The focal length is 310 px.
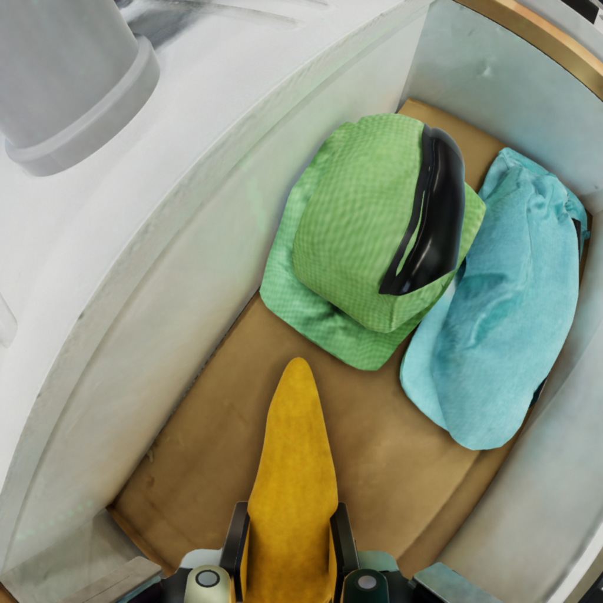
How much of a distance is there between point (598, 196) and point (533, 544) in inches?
7.58

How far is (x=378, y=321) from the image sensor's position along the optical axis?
4.39 inches

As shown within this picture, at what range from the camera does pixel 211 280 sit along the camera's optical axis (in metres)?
0.105

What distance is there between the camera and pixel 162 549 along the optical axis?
11.9 centimetres

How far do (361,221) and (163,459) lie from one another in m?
0.147

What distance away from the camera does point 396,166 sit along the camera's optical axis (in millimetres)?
93

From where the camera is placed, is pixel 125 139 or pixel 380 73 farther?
pixel 380 73

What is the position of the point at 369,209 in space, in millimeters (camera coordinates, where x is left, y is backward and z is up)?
(-21, -92, 28)

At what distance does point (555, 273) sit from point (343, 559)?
0.140m

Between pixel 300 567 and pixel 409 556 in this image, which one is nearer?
pixel 300 567

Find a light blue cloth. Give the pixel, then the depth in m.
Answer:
(483, 350), 0.106 m

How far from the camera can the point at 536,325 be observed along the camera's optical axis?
10.3 centimetres

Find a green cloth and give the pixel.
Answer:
(351, 273)

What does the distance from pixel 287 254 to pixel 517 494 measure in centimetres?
14.3

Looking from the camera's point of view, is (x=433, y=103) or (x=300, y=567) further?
(x=433, y=103)

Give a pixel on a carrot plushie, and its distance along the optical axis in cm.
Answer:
(289, 457), 9.7 cm

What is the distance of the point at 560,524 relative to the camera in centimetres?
6.1

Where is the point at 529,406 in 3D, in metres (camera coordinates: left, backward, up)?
(-0.100, -0.107, -0.046)

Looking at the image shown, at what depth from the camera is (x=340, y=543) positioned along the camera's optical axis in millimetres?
77

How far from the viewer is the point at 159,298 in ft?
0.264
